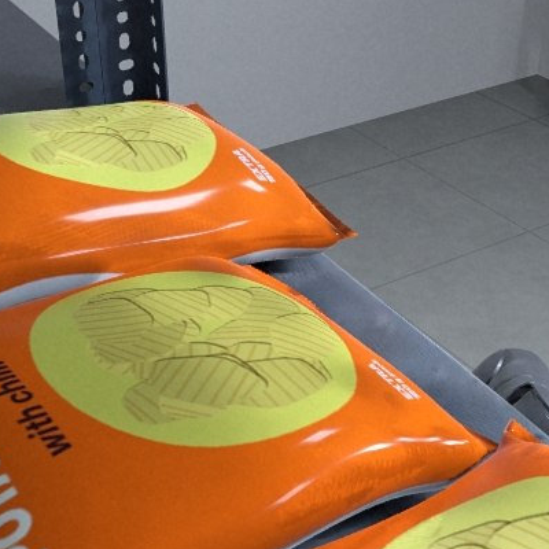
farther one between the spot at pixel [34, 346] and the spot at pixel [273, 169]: The spot at pixel [273, 169]
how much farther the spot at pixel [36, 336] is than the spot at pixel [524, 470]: 8.9 cm
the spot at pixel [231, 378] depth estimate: 48.3 cm
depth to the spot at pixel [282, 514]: 42.9 cm
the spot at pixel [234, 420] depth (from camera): 45.6 cm
